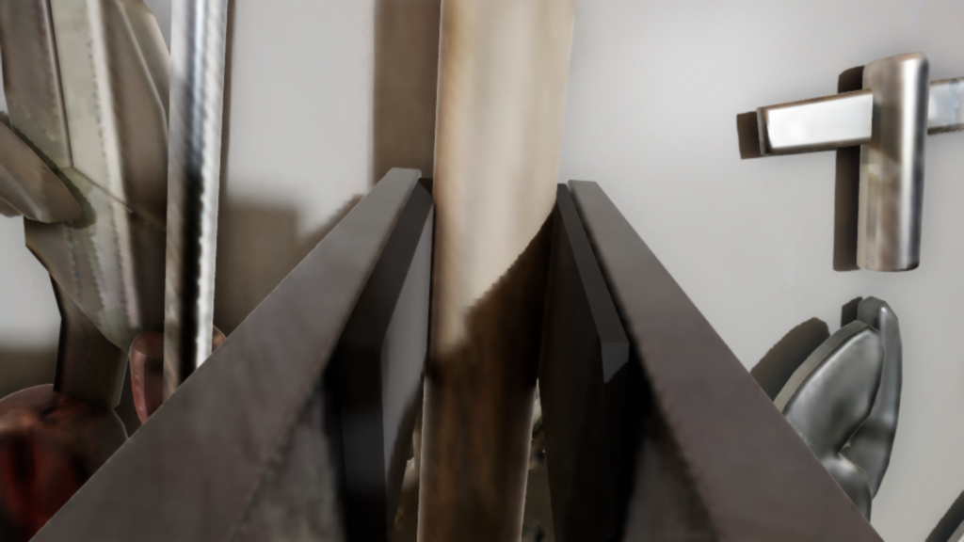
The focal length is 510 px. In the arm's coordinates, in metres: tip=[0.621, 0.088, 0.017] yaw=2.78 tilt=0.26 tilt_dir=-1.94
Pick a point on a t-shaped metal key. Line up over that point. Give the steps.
T-shaped metal key: pixel (897, 149)
Going straight down, the gripper lands at: (488, 232)
Error right in the image ≈ 0.070 m
Error up in the image ≈ 0.020 m
Image right, in the arm's axes = (cos(yaw), sin(yaw)) = (cos(2.78), sin(2.78)) = (-0.935, 0.354)
Image up, in the arm's axes = (-sin(yaw), cos(yaw)) = (-0.354, -0.935)
Move = error right × image right + error up × image up = 0.070 × (-0.935, 0.354) + 0.020 × (-0.354, -0.935) = (-0.073, 0.006) m
Target = tip + move = (0.621, 0.088) + (-0.073, 0.006) = (0.548, 0.094) m
Distance to move = √((-0.073)² + 0.006²) = 0.073 m
Lined up before moving (within 0.02 m)? 0.073 ≥ 0.02, so no
